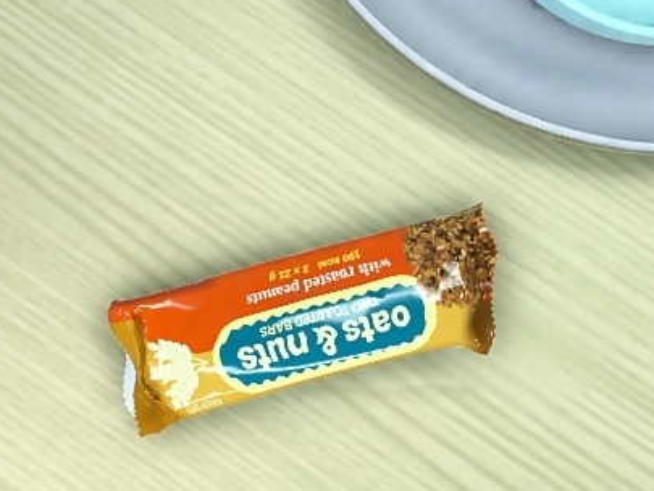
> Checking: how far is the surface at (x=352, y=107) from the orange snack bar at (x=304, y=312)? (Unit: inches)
roughly 3.0 inches
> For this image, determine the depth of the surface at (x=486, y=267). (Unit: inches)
11.3 inches, roughly.
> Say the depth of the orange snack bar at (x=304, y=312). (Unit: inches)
I'd say 10.9 inches.
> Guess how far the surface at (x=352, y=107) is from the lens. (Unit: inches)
12.4 inches, roughly.
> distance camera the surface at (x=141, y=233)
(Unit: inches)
Its depth is about 11.9 inches.
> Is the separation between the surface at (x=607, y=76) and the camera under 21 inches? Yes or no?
yes
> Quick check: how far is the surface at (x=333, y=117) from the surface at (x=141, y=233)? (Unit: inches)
My estimate is 2.9 inches.
